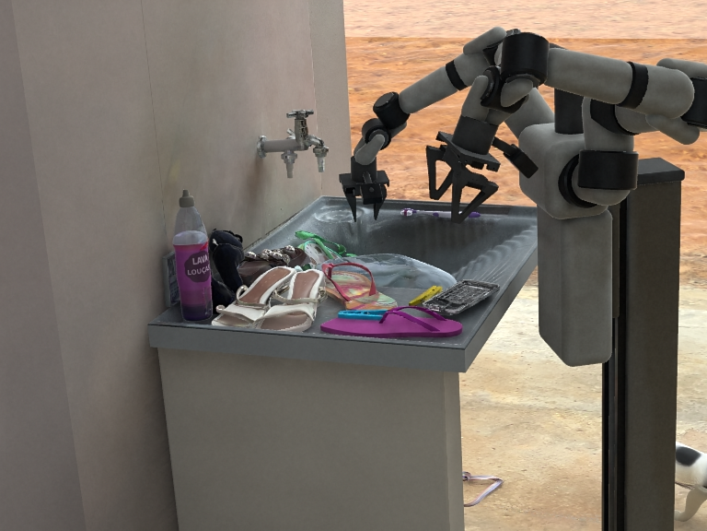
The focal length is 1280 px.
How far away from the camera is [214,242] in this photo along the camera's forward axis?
7.952ft

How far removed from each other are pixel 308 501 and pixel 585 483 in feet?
5.590

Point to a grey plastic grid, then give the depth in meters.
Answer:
(469, 292), 2.321 meters

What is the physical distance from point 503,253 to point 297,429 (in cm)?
67.2

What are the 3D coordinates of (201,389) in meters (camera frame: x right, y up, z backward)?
(-0.272, -0.221, -2.277)

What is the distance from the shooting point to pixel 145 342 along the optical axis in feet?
7.358

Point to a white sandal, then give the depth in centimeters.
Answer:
(295, 317), 225.2 centimeters

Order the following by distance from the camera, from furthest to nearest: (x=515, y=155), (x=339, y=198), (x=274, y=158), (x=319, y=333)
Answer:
(x=339, y=198)
(x=274, y=158)
(x=319, y=333)
(x=515, y=155)

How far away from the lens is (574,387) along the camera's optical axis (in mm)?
4501

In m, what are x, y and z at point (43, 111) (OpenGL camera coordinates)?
(-0.464, 0.231, -1.911)

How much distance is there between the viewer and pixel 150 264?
224.3 centimetres

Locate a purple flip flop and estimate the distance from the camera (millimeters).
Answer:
[364,327], 2196 millimeters

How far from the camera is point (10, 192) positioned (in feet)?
6.046

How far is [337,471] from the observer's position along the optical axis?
7.330 feet

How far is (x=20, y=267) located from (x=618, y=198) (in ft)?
3.113

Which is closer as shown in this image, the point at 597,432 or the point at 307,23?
the point at 307,23

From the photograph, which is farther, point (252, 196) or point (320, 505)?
point (252, 196)

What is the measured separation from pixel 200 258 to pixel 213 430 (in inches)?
12.27

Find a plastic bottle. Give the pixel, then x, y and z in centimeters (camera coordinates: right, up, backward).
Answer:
[195, 293], at (-28.1, -5.0, -227.5)

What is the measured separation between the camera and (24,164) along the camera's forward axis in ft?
6.139

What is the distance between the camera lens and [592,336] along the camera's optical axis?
88.79 inches
